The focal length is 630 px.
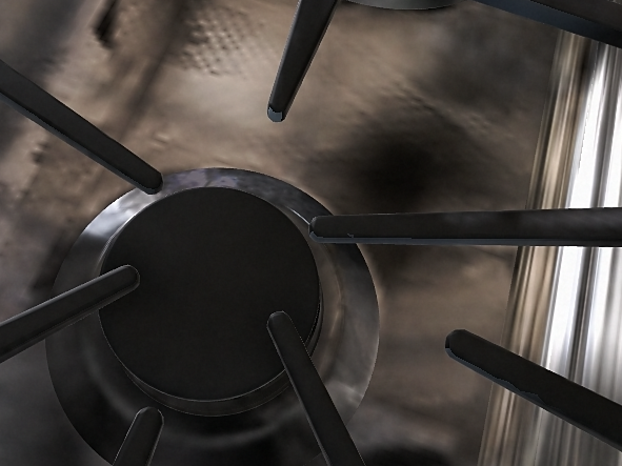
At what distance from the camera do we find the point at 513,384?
5.99 inches

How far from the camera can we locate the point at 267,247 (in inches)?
7.56

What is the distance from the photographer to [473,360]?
15.3 cm

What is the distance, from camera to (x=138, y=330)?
0.178 meters

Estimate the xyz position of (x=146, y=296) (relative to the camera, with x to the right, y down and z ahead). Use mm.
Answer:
(-48, 18, 182)

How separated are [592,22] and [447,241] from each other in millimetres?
93

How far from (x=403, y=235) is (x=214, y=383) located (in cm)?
6.7

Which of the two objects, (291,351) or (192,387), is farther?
(192,387)

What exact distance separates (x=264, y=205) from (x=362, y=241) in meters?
0.045

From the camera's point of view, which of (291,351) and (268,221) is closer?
(291,351)

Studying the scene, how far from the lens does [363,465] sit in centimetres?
14.1

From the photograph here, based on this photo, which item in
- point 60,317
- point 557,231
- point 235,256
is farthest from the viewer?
point 235,256

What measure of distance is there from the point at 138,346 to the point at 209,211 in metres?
0.045

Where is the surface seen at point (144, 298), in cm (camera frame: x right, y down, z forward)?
(-4.8, 1.9, 18.2)

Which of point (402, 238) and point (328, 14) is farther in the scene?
point (328, 14)

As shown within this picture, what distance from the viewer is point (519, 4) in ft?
0.654

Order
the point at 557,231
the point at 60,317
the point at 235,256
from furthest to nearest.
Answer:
the point at 235,256, the point at 557,231, the point at 60,317

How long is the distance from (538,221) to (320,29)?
3.26 inches

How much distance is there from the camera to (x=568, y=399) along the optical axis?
0.152 metres

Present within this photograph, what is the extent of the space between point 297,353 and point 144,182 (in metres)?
0.058

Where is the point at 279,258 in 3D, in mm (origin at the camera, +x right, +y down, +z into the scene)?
(-10, 8, 191)

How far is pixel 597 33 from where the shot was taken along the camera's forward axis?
0.201 metres

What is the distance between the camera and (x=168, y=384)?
0.572ft
